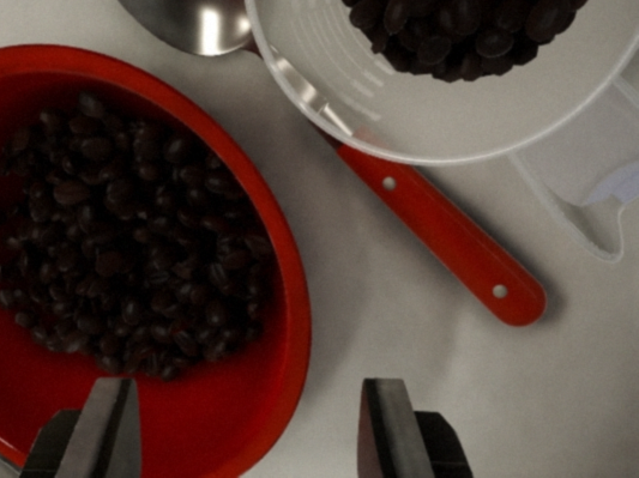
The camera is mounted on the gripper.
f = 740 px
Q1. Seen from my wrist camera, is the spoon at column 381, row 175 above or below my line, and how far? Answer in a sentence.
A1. In the wrist view, the vertical jog that puts the tool tip in line with the spoon at column 381, row 175 is 0.3 in up.

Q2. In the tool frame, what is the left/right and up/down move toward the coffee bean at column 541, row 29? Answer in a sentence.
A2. The alignment correction needed for the coffee bean at column 541, row 29 in the end effector's frame is 2.9 in to the right and 2.3 in up.

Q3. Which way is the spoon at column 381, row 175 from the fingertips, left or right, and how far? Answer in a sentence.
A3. Measured sideways from the fingers, the position of the spoon at column 381, row 175 is 1.7 in to the right.

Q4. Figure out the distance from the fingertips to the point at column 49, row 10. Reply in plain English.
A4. Straight-line range from the fingertips to the point at column 49, row 10: 7.8 in.

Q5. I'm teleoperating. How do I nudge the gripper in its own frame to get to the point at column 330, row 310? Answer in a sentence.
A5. Shift 1.2 in to the right, 2.0 in down and 5.4 in forward.

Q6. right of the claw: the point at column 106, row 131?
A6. No

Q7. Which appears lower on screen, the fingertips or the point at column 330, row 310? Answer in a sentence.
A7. In the camera image, the fingertips appear lower than the point at column 330, row 310.

